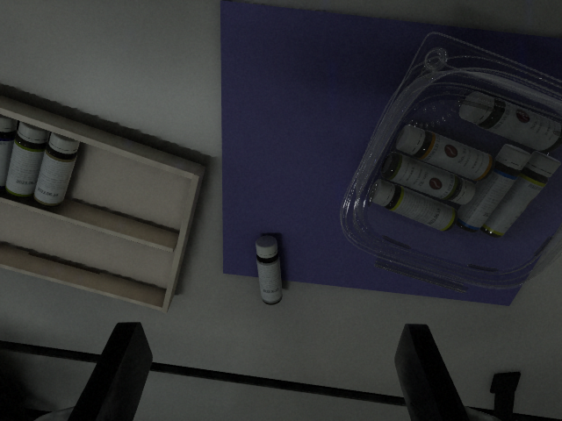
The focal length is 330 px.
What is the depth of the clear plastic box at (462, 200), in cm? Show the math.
True size ≈ 17.2 cm
Endpoints: (429, 283), (518, 63)
Size in pixels = √((518 - 429)² + (283 - 63)²) = 237 px
Distance = focal length · true size / size in pixels = 330 · 17.2 / 237 = 23.9 cm
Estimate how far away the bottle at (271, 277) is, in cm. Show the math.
True size ≈ 2.3 cm
Endpoints: (259, 279), (280, 277)
Size in pixels = √((280 - 259)² + (279 - 277)²) = 21 px
Distance = focal length · true size / size in pixels = 330 · 2.3 / 21 = 36.1 cm
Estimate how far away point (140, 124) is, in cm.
29.4
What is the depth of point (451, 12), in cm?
24.0
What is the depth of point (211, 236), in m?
0.351
